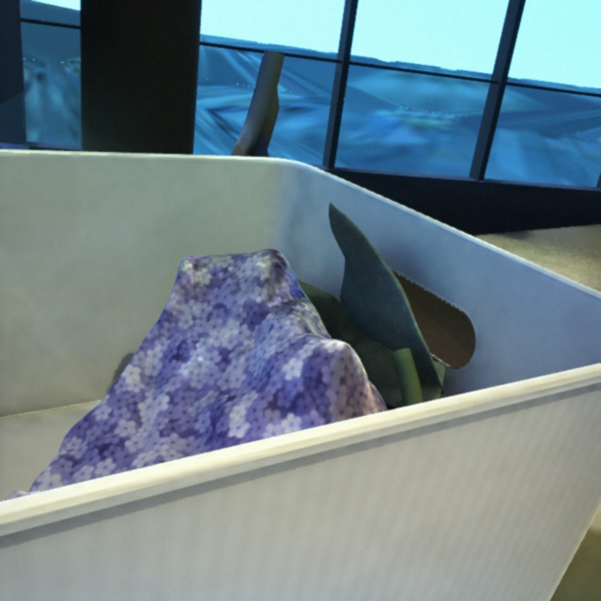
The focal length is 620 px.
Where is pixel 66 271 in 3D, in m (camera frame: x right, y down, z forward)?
(-0.142, -0.017, 0.379)

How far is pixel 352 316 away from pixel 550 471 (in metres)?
0.17

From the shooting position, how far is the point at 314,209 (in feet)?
1.35

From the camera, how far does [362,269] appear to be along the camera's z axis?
312mm

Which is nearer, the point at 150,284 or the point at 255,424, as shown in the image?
the point at 255,424

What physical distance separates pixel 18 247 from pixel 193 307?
0.388 feet

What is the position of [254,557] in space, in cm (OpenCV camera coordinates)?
(-1.1, 5.9, 14.2)

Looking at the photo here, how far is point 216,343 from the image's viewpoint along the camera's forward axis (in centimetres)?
30.8

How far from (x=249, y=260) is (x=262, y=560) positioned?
0.20 m

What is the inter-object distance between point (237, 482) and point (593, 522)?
330 mm

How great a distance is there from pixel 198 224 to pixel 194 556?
11.90 inches

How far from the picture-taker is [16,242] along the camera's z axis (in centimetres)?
35.9

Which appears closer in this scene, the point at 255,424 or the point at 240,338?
the point at 255,424

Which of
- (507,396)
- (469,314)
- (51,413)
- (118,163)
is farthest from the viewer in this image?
(51,413)

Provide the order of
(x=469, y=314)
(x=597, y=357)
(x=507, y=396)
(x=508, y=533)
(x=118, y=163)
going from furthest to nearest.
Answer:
(x=118, y=163)
(x=469, y=314)
(x=597, y=357)
(x=508, y=533)
(x=507, y=396)

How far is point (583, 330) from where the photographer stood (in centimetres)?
25.1

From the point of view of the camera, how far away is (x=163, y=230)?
40.1 cm

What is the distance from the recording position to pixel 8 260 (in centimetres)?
36.0

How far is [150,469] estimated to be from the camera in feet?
0.37

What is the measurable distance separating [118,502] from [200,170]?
1.035 ft

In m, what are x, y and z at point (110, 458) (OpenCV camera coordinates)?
(-0.084, 0.070, 0.276)

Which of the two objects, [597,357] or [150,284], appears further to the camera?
[150,284]

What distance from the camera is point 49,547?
0.357ft
